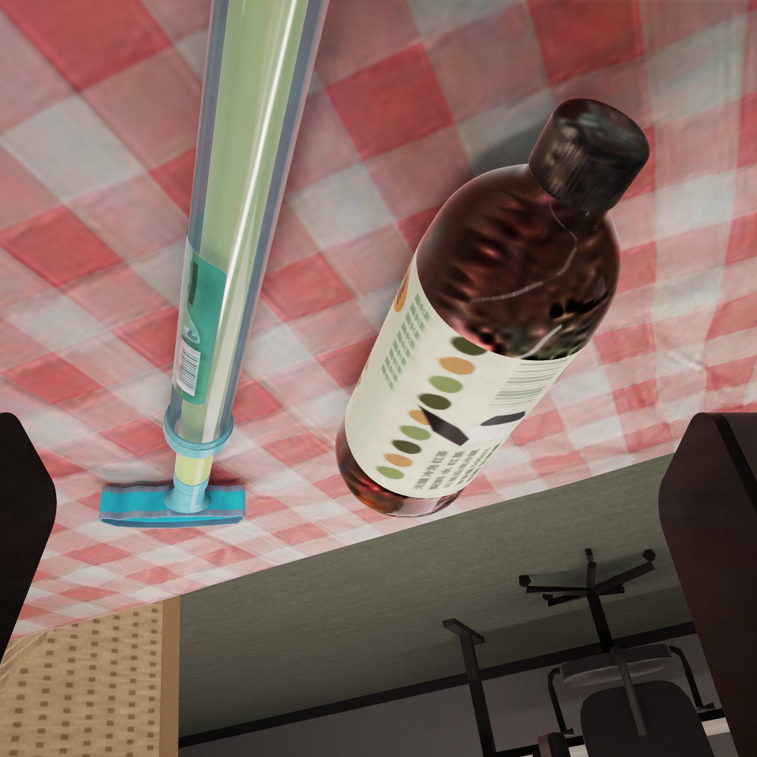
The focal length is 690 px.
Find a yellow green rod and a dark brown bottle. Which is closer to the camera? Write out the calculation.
Yellow green rod: pixel (255, 60), depth ~ 16.0 cm
Dark brown bottle: pixel (456, 398), depth ~ 23.6 cm
Comparison: 16.0 < 23.6
Closer to the camera: yellow green rod
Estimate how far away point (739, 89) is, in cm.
22.4
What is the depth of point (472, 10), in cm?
18.9
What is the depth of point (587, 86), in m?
0.215
